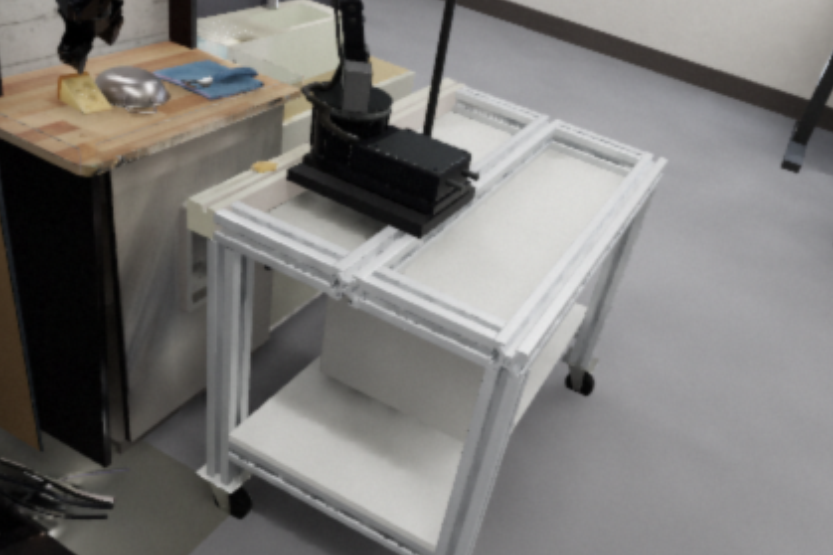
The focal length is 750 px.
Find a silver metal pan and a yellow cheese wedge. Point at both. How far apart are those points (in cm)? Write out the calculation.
Silver metal pan: pixel (134, 80), depth ≈ 95.5 cm
Yellow cheese wedge: pixel (80, 100), depth ≈ 91.2 cm
Difference across the image ≈ 5.8 cm
Depth difference = 95.5 − 91.2 = 4.3 cm
Straight-line distance = √(difference across the image² + depth difference²) = √(5.8² + 4.3²) = 7.2 cm
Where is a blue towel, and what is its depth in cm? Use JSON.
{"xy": [195, 72], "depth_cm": 107.2}
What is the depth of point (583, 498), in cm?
125.9
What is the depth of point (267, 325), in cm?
135.4
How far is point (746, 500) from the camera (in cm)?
133.4
